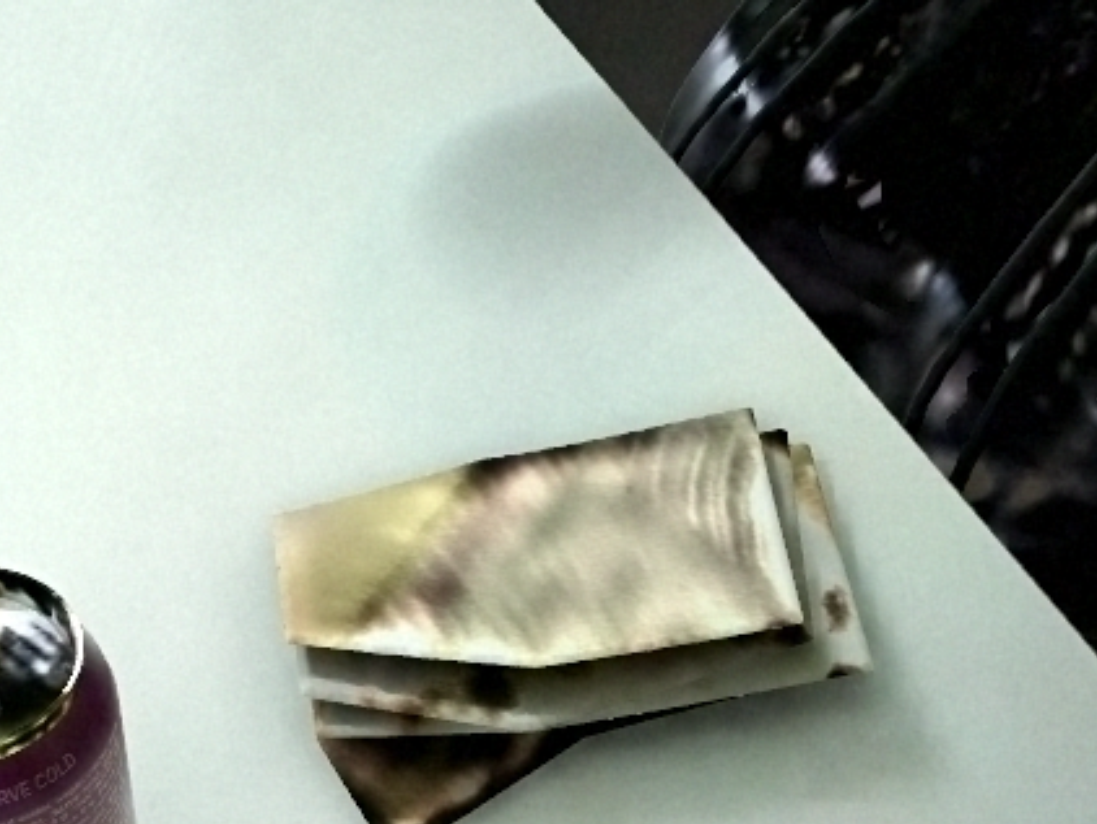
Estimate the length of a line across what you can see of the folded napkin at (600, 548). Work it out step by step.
Physical span ~ 14.7 cm
Endpoints: (283, 612), (777, 514)
Span in pixels = sqrt((777 - 283)**2 + (612 - 514)**2) = 504 px
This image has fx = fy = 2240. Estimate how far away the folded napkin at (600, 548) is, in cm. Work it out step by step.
Depth = focal length * physical span / span in pixels = 2240 * 14.7 / 504 = 65.3 cm
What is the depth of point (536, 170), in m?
0.801
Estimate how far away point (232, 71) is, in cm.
85.2
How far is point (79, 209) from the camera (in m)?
0.792
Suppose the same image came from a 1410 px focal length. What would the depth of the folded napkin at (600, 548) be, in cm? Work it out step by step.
Depth = focal length * physical span / span in pixels = 1410 * 14.7 / 504 = 41.1 cm
